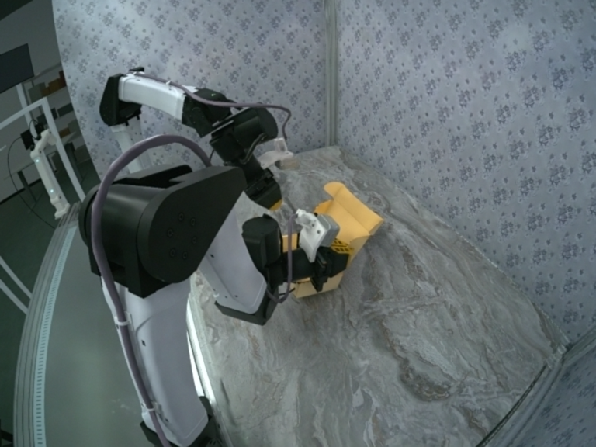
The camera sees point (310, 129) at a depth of 109.7 centimetres.
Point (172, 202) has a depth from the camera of 14.5 centimetres.
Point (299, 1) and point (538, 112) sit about 86.9 centimetres from each other.
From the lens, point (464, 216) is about 64.5 centimetres away.
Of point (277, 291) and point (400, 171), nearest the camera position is point (277, 291).
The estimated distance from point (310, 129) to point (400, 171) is 45.6 centimetres.
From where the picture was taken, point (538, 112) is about 34.5 centimetres away.
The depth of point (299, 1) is 73.1 centimetres.
